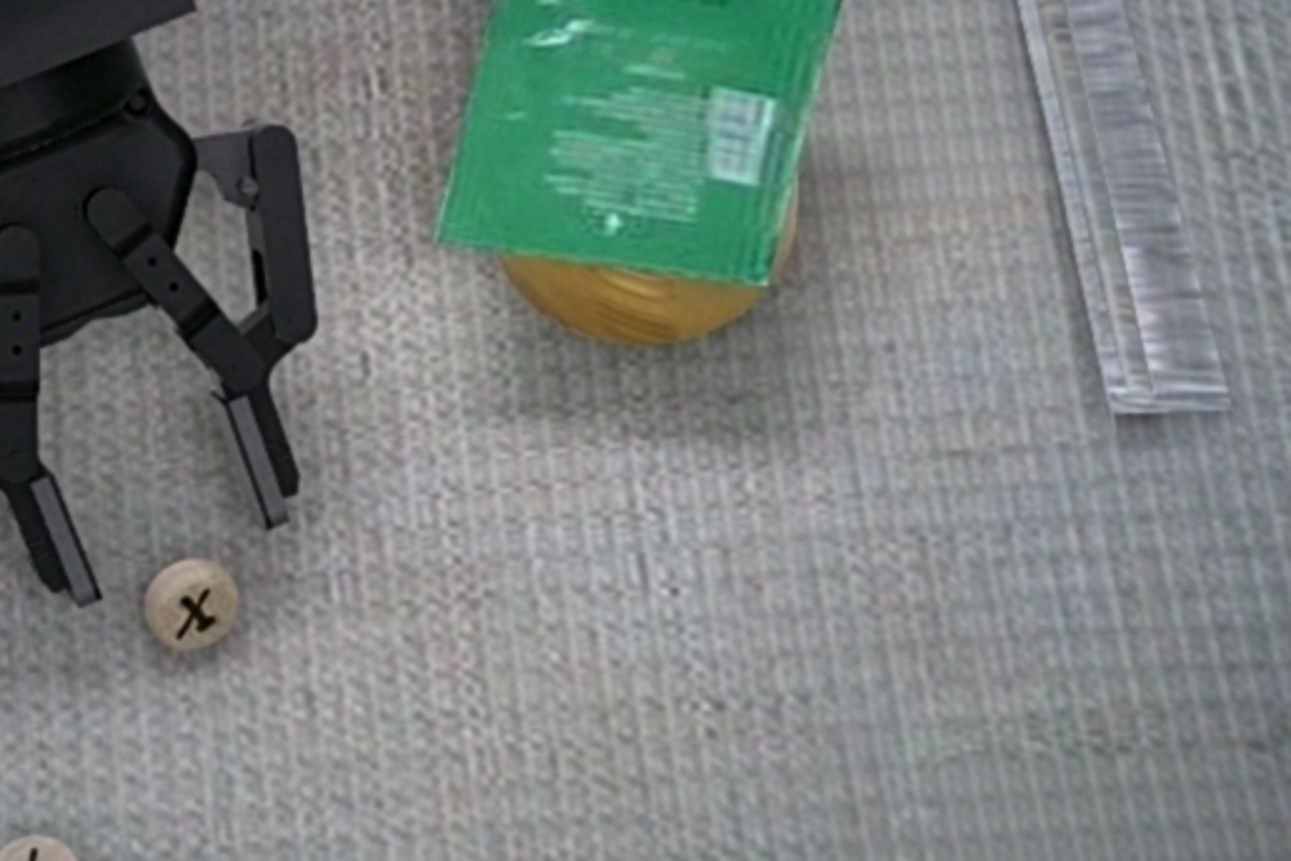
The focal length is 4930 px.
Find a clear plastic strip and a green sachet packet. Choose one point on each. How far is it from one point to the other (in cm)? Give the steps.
Clear plastic strip: at (1152, 261), depth: about 137.2 cm
Green sachet packet: at (599, 63), depth: about 135.3 cm
Difference across the image: about 16.4 cm
Depth difference = 137.2 - 135.3 = 1.9 cm
Total distance = sqrt(difference across the image^2 + depth difference^2) = sqrt(16.4^2 + 1.9^2) = 16.5 cm
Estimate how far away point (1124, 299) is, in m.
1.361
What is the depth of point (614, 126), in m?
1.343
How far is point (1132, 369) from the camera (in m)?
1.349
